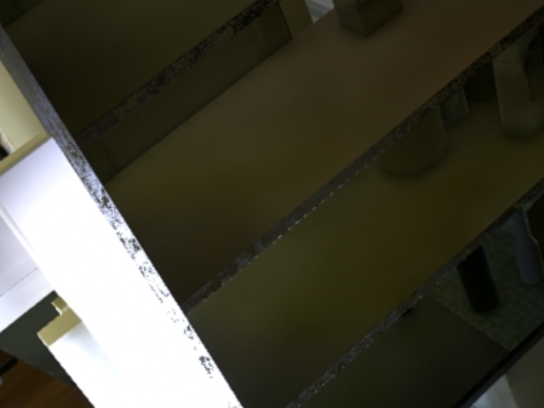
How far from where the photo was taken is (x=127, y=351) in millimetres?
1216

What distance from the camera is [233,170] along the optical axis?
1.409 metres

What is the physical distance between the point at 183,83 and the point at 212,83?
5.1 centimetres

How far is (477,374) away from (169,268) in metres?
0.685

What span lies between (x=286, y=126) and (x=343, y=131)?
92mm

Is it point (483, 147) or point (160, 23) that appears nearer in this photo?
point (160, 23)

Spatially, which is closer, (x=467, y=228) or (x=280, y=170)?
(x=280, y=170)

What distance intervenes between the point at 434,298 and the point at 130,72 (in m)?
0.954

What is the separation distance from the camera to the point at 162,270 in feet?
4.329

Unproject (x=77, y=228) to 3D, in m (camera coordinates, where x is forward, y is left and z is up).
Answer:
(1.099, 0.208, -0.027)

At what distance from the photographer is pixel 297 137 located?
1.412 metres

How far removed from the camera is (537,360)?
6.380ft

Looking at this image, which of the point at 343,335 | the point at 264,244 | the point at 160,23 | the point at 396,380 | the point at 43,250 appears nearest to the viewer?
the point at 43,250

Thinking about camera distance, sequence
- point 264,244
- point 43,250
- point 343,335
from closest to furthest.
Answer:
1. point 43,250
2. point 264,244
3. point 343,335

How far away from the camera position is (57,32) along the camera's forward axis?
124.1cm

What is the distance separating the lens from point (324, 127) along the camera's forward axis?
1.407 metres

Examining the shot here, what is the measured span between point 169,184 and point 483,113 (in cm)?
60.9

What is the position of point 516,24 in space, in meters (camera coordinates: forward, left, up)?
(1.422, -0.337, 0.247)

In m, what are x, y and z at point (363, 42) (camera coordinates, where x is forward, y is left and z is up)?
(1.513, -0.134, 0.238)

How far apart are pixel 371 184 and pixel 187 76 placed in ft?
1.300

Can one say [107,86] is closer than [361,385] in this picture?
Yes

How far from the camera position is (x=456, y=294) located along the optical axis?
1.890 metres

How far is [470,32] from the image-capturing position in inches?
56.87
